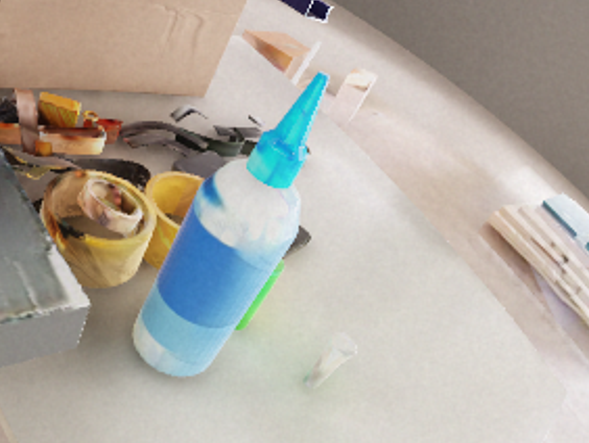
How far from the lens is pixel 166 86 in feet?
2.14

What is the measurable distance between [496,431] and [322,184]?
0.36 m

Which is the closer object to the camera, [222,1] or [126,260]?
[126,260]

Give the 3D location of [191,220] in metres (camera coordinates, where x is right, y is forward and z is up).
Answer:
(-0.056, 0.280, 0.001)

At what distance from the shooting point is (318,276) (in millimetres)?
504

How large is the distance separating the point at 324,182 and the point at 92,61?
0.32 m

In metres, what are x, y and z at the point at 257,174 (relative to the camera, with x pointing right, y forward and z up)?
(-0.018, 0.266, 0.024)

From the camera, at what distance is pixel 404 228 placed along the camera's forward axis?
0.69 meters

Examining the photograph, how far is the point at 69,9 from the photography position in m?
0.49

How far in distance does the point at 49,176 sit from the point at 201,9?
303mm

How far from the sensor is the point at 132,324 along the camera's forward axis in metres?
0.35

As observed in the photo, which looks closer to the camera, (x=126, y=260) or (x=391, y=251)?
(x=126, y=260)

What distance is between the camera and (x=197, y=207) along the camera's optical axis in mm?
275

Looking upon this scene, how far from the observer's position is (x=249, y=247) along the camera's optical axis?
0.27 m

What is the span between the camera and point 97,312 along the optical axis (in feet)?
1.11

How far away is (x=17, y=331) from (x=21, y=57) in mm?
403

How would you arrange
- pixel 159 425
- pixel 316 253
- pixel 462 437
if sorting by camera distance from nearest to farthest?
pixel 159 425
pixel 462 437
pixel 316 253
